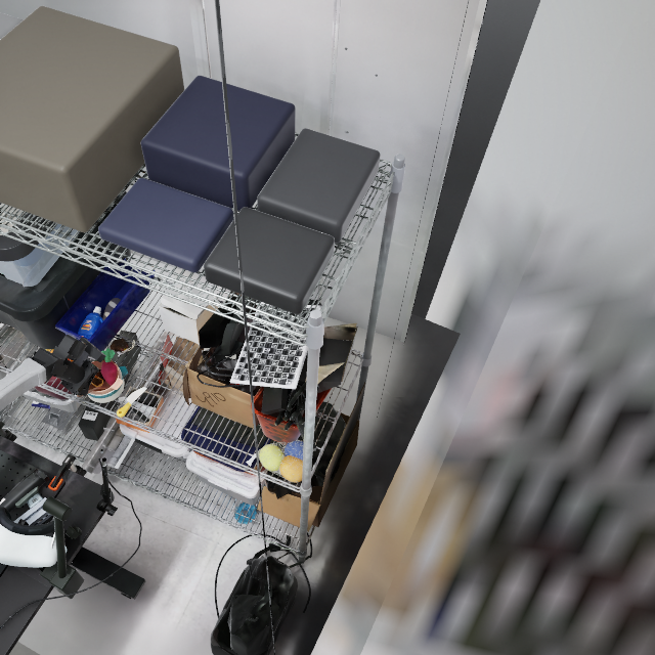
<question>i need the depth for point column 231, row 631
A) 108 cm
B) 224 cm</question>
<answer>B)</answer>
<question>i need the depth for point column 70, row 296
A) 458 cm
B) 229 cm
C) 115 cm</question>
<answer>B)</answer>
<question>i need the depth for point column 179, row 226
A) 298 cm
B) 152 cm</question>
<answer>B)</answer>
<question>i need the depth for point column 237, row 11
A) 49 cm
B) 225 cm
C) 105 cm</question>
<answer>B)</answer>
